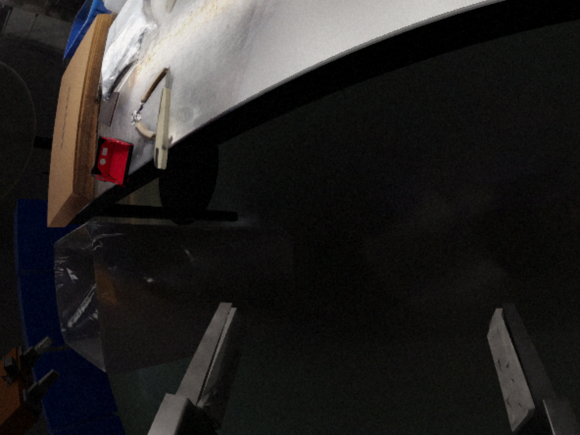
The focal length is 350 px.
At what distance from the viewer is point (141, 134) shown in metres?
0.544

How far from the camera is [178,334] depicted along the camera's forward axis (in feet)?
2.824

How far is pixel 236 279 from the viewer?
1.030 metres

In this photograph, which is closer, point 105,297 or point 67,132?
point 105,297

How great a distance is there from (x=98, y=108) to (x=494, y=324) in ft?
2.928

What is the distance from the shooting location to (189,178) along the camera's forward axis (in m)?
1.630

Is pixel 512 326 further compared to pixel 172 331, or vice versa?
pixel 172 331

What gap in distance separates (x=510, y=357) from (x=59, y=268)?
1.312 m

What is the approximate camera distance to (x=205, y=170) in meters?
1.548

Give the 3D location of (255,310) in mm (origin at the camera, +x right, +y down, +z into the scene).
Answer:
(-114, 283, 1074)

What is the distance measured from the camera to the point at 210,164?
5.008 feet

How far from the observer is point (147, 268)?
81.4 centimetres

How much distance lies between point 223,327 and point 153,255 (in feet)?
2.590

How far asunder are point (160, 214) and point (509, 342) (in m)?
1.191

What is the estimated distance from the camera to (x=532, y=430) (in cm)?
6.4

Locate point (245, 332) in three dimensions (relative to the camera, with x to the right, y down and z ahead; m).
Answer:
(-0.017, 0.040, 0.121)

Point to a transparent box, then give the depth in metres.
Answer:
(166,295), 0.847 metres

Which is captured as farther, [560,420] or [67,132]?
[67,132]
